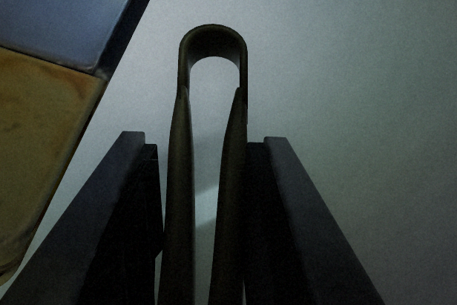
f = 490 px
Would the surface at (147,57) remain out ahead of the end effector after it moves 3 centimetres forward? Return a boolean. true
From the tips of the fingers, how far forward along the approach axis is the surface at (446,179)? Reply in plain English. In the gripper's forward direction, the gap from the tips to the surface at (446,179) measures 3.8 centimetres.
Before grasping the surface at (5,53), what lateral and vertical alignment move is needed? Reply in plain English. Aligning the claw with the surface at (5,53) in the gripper frame takes 5.5 centimetres left and 1.4 centimetres up.
